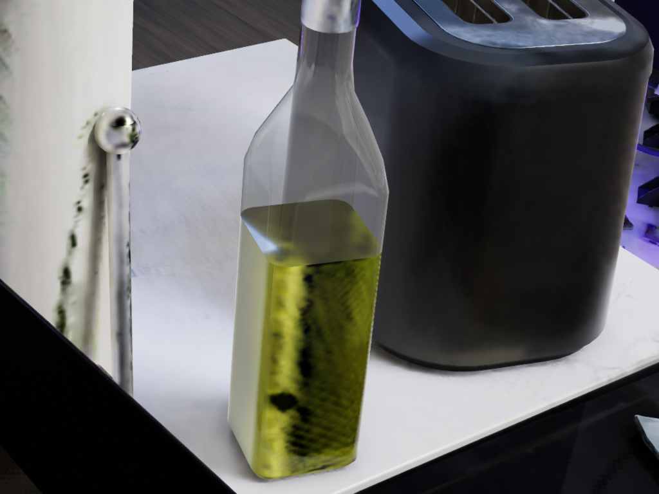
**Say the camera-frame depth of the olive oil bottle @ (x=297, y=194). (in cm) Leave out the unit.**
68.2

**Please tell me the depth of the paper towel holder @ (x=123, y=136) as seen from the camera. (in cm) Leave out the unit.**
59.2

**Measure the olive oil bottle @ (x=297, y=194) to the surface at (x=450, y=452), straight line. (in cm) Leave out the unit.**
19.3

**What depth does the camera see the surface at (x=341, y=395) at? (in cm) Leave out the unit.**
75.1

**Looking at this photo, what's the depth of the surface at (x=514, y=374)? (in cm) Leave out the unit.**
86.6

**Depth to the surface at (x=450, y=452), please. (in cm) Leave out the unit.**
80.1

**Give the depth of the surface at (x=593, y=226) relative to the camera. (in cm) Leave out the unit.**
83.6

